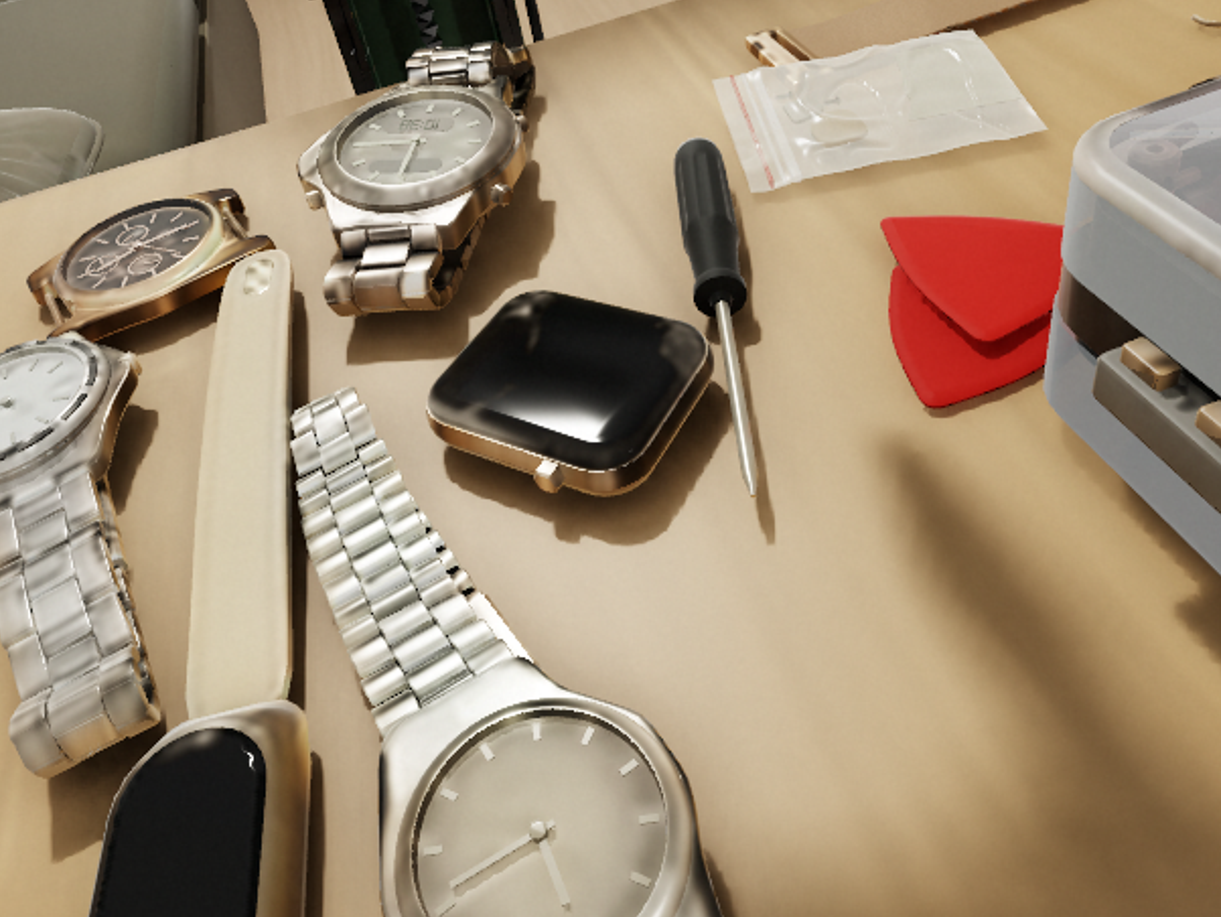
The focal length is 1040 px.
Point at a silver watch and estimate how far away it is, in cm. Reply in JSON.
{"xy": [530, 792], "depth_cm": 11.1}
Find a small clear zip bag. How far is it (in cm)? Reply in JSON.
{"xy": [812, 114], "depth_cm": 21.8}
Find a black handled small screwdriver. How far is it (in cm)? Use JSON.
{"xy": [694, 201], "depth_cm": 19.5}
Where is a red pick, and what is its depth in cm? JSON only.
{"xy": [966, 276], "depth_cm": 17.5}
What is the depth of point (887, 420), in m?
0.159
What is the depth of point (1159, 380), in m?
0.116
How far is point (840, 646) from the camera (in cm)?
13.2
